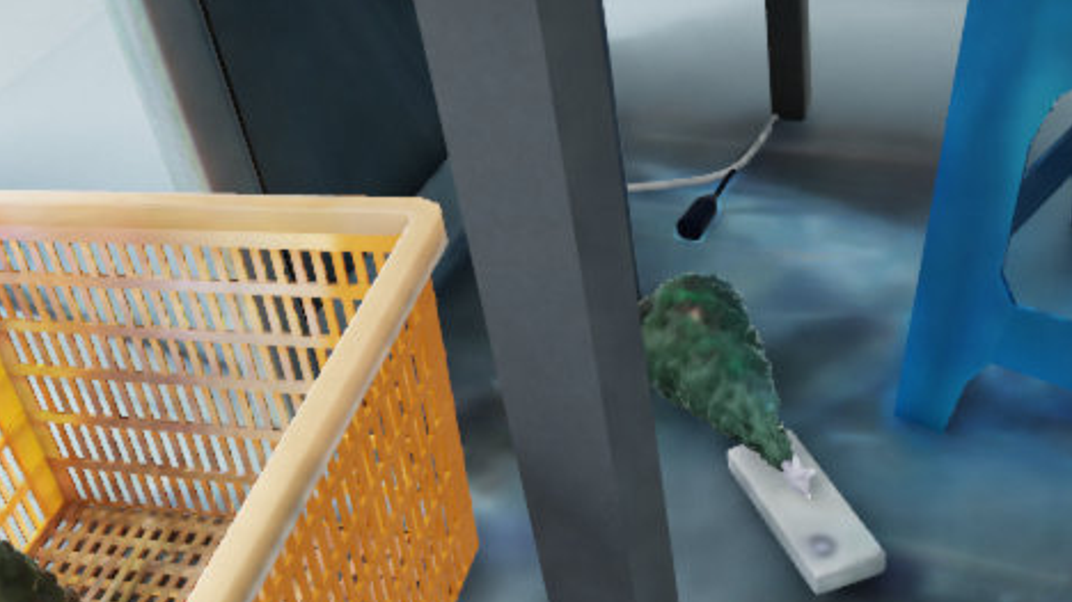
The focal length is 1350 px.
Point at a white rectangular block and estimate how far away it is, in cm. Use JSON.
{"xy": [812, 541], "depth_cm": 89.8}
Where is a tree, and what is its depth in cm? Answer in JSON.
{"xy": [702, 376], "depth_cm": 99.0}
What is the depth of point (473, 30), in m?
0.557
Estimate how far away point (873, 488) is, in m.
0.952
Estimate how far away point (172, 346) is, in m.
0.960
